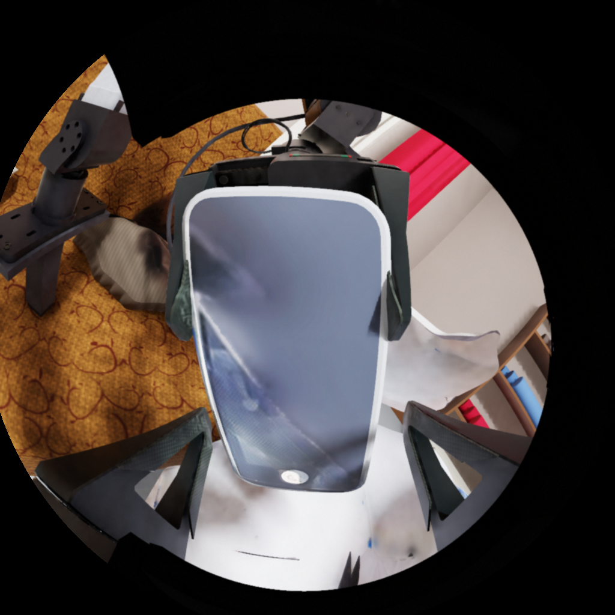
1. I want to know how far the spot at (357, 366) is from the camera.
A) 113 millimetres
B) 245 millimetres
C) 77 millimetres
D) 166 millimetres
C)
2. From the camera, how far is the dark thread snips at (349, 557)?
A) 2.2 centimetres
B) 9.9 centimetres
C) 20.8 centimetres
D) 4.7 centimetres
B)
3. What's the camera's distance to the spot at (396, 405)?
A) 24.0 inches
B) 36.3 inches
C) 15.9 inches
C)
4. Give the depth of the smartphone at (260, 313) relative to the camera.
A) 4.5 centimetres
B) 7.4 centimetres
B)
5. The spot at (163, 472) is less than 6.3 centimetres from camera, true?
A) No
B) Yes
A)
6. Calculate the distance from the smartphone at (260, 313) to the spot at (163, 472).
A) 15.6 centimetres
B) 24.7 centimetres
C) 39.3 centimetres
A)
